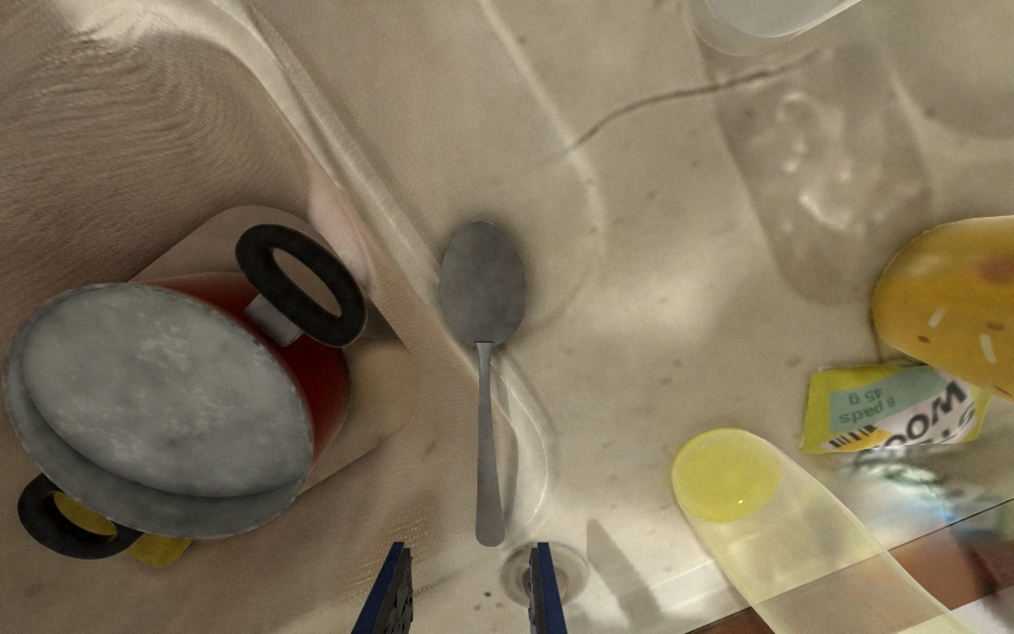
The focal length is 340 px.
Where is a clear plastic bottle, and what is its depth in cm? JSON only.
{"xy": [828, 577], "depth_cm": 11.5}
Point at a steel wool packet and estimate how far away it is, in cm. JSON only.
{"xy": [952, 410], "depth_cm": 17.3}
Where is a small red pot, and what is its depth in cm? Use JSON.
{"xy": [203, 451], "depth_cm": 25.0}
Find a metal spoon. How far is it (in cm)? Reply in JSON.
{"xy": [489, 279], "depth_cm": 16.0}
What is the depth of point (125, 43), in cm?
14.8
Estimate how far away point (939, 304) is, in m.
0.137
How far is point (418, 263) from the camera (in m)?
0.163
